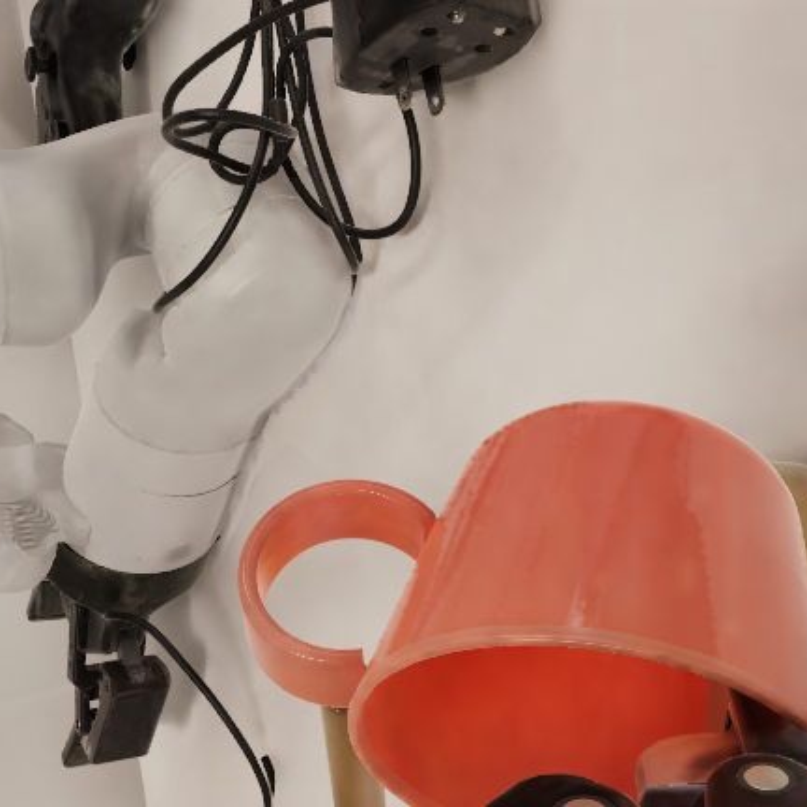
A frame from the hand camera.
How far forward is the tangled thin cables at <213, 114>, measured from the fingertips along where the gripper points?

roughly 258 millimeters

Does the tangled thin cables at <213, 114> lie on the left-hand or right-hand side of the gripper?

left

